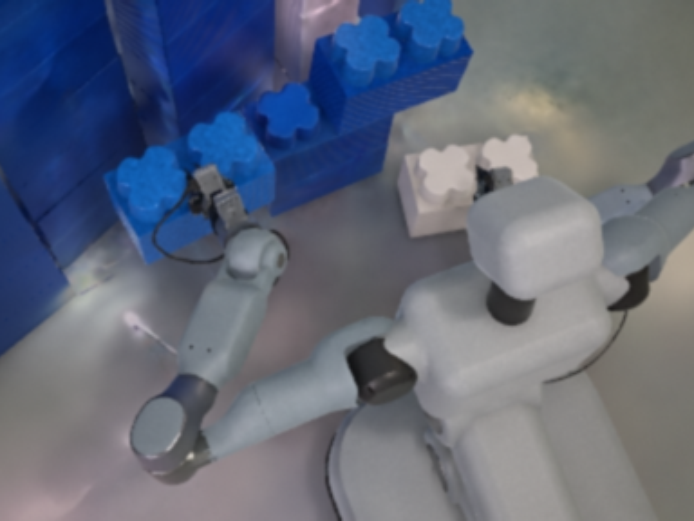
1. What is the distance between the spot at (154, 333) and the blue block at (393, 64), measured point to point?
0.83 m
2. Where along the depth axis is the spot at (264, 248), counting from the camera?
1.69 m
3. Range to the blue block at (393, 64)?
2.02 m
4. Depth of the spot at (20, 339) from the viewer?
2.29 m
